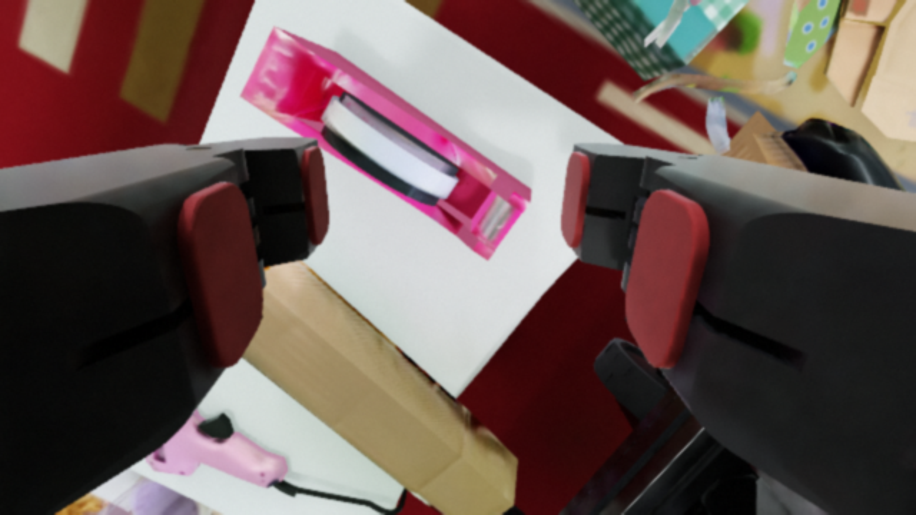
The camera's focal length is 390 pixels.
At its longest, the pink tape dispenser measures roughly 16.8 centimetres.
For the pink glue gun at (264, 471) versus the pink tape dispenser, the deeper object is the pink glue gun.
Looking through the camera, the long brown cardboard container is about 30.4 centimetres away.
